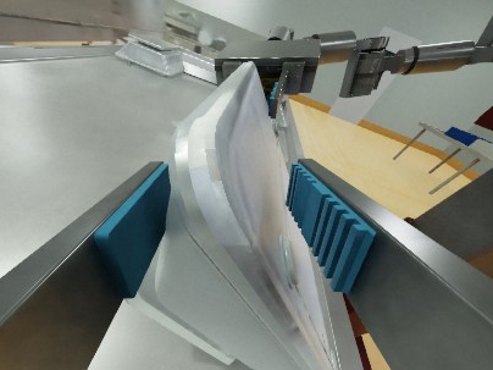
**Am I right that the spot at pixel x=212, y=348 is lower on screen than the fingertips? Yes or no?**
Yes

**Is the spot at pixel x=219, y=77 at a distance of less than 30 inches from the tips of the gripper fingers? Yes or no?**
Yes

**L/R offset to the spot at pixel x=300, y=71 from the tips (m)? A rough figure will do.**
Right: 0.09 metres

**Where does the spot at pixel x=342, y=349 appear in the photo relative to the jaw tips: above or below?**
Below

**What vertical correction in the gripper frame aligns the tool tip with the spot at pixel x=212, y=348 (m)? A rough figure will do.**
Down: 0.19 metres

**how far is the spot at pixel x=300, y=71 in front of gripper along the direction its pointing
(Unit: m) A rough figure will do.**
Approx. 0.21 metres

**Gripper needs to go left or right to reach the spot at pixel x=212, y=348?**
Left

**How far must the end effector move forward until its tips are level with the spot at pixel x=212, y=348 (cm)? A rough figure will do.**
Approx. 2 centimetres

